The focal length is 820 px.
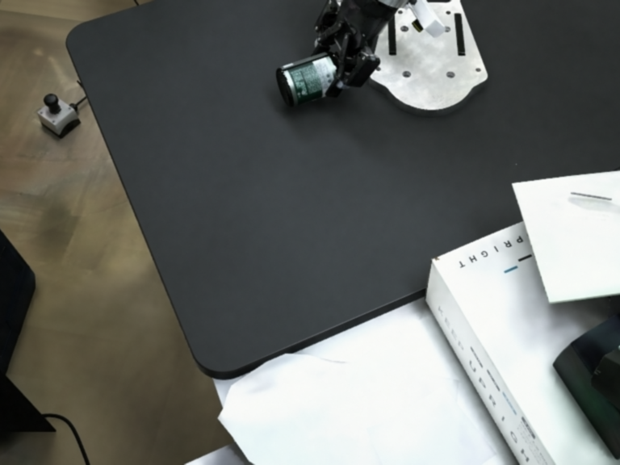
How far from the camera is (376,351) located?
1.091 m

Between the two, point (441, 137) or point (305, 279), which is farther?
point (441, 137)

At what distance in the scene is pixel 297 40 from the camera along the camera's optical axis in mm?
1368

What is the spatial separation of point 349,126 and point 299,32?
217 millimetres

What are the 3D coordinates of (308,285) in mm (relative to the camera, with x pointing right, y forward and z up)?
(-2, 1127, -73)

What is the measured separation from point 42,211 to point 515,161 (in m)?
1.305

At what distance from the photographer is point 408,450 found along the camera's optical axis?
1.029m

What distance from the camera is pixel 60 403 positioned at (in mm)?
1818

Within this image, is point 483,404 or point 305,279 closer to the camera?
point 483,404

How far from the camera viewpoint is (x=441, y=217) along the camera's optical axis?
118.0 centimetres

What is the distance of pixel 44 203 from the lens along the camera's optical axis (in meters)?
2.095

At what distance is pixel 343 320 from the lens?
1.098m

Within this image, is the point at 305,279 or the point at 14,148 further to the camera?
the point at 14,148

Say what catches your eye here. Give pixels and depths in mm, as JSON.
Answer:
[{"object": "dark pill bottle", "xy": [303, 81], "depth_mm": 1225}, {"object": "tilted white board", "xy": [614, 253], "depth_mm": 930}]

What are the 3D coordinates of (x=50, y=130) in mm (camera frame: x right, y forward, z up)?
(-694, 2210, 273)

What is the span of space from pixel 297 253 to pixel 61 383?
0.924m

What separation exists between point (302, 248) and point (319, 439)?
0.889ft

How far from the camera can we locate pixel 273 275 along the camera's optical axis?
113.7 cm
